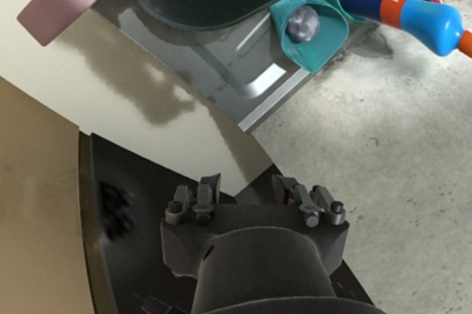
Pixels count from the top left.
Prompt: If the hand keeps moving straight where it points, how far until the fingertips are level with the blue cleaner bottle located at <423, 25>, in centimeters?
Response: 1.8

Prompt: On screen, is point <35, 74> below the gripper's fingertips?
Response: no

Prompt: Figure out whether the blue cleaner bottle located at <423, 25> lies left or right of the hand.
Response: right

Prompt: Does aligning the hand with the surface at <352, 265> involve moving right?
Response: yes

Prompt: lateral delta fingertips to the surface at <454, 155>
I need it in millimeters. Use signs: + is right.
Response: +298

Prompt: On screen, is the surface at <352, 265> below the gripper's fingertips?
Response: yes

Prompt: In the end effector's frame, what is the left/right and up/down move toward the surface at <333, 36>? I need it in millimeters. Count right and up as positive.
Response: (+141, +171)

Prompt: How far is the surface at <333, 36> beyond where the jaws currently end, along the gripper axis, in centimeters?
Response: 15.2

